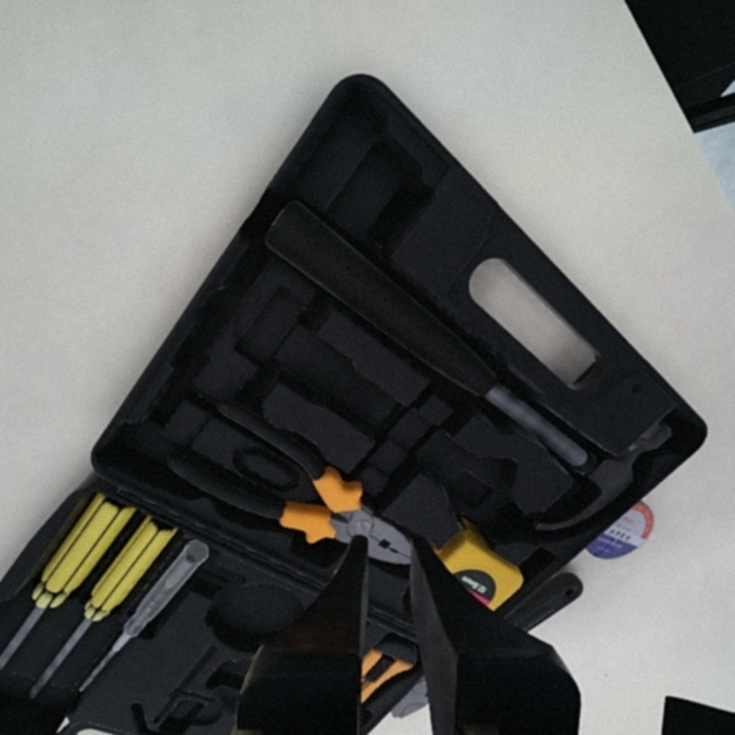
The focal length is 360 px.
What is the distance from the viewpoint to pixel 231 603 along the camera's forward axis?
0.778 ft

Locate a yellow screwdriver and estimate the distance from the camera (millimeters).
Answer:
(99,515), 191 millimeters

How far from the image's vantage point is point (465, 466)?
21.7 cm

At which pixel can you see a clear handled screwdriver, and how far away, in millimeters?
[183,569], 207 millimeters

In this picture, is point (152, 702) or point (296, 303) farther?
point (152, 702)

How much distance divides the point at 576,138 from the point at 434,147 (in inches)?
3.42

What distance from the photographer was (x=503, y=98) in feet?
0.546

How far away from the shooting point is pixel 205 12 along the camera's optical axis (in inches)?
5.69

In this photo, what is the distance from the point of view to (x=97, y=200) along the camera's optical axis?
6.38 inches

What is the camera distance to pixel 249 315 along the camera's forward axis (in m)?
0.174

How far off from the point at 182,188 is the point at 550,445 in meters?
0.237

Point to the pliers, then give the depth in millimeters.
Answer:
(347, 512), 205 millimeters

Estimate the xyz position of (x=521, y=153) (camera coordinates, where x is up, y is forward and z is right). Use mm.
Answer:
(105, 175, 76)

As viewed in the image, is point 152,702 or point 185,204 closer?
point 185,204

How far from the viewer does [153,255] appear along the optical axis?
0.565 feet

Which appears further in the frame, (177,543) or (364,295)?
(177,543)

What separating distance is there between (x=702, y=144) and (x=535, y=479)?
119.9 cm

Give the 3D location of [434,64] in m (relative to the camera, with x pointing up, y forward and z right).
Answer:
(0.135, 0.159, 0.030)

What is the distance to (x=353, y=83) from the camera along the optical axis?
0.438 ft

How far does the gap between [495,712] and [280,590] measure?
8.13 inches
